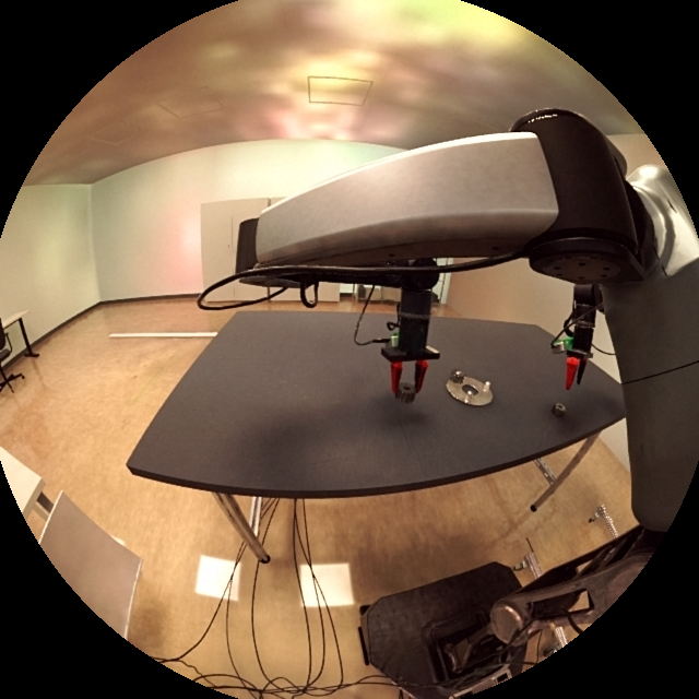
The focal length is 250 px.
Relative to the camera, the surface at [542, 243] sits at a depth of 4.4 in.
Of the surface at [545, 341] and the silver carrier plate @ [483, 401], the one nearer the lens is the silver carrier plate @ [483, 401].
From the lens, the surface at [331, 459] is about 16.8 in away.
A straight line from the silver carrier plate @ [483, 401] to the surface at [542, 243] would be 22.5 in long.
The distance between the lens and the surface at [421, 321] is 17.3 in.
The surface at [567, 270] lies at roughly 4.6 in from the camera.
